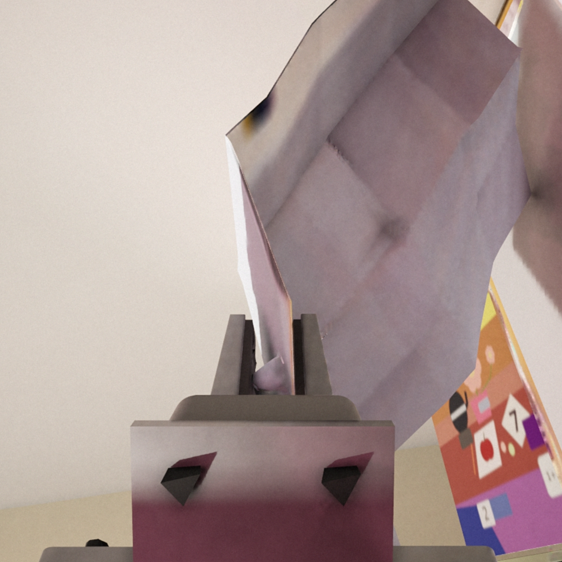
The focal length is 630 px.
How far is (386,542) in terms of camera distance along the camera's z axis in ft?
0.213

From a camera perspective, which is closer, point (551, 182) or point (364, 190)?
point (364, 190)

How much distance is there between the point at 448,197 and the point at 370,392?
9.8 centimetres

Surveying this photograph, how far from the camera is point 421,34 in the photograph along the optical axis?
311 mm

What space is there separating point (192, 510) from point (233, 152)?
0.370 ft

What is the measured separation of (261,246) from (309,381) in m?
0.032

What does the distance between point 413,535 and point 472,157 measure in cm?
159.4

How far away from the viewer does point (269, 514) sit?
0.212ft

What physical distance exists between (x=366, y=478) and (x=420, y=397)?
0.819 ft

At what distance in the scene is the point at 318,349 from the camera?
148 millimetres

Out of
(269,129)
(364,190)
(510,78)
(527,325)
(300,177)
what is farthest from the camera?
(527,325)

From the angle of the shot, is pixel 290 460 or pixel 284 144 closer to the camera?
pixel 290 460

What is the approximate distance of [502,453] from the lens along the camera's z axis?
53.7 cm

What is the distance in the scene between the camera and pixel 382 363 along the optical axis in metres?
0.279

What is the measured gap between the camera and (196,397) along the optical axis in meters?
0.080

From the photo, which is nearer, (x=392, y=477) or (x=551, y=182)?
(x=392, y=477)

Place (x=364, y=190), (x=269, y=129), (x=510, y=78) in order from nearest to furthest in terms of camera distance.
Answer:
(x=269, y=129)
(x=364, y=190)
(x=510, y=78)

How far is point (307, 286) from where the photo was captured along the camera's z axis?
238 mm

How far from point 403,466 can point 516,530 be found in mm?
1306

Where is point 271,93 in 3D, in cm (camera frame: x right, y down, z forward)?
(-0.3, -5.7, 19.1)

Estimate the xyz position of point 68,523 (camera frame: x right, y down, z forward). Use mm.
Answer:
(-552, 630, 1628)

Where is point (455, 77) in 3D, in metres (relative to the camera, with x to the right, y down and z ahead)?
(0.086, -0.101, 0.309)

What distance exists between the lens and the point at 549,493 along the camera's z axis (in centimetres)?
47.0
